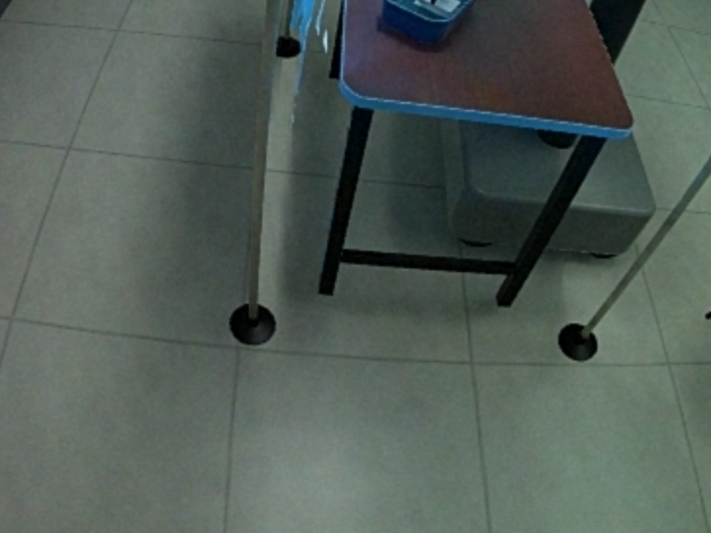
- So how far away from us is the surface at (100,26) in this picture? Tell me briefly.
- Close to 8ft.
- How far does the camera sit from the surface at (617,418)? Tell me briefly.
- About 6ft from the camera.
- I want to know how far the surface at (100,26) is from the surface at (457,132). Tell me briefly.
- Approximately 5ft.
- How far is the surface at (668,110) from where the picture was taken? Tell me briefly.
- The depth is 8ft.
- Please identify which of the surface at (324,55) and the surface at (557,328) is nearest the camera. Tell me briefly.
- The surface at (557,328) sits closer.
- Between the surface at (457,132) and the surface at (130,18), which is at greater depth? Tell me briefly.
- The surface at (130,18) is more distant.
